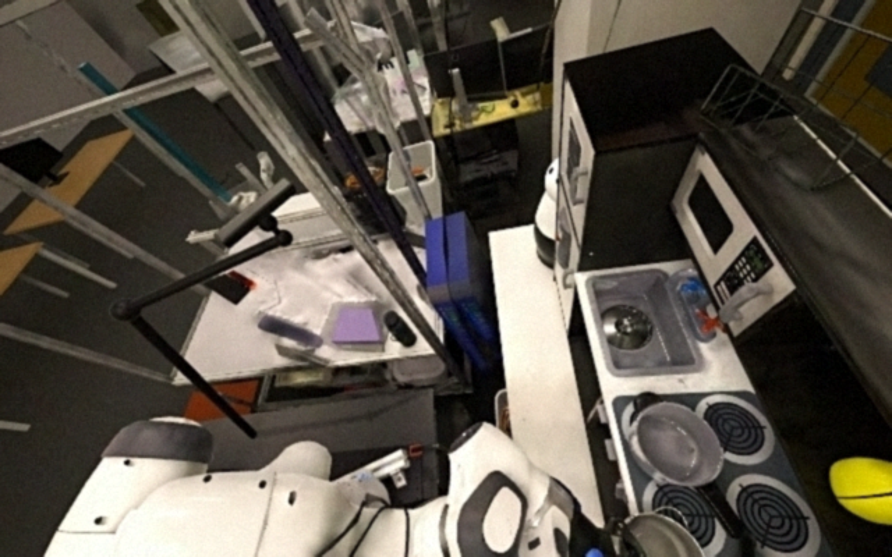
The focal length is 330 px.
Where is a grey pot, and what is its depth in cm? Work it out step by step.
Pixel: (682, 433)
Edge pixels: (677, 484), (716, 434)
Size in the image = √((716 − 677)² + (484 − 434)²) = 63 px
Real size ≈ 10.7 cm
Distance = focal length × real size ÷ size in the image = 330 × 10.7 ÷ 63 = 56.0 cm
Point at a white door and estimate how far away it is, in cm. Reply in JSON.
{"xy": [574, 171], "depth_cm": 63.0}
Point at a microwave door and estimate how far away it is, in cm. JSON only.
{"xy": [725, 251], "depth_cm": 49.3}
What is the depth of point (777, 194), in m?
0.430
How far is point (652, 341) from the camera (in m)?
0.777
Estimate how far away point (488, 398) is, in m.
2.085
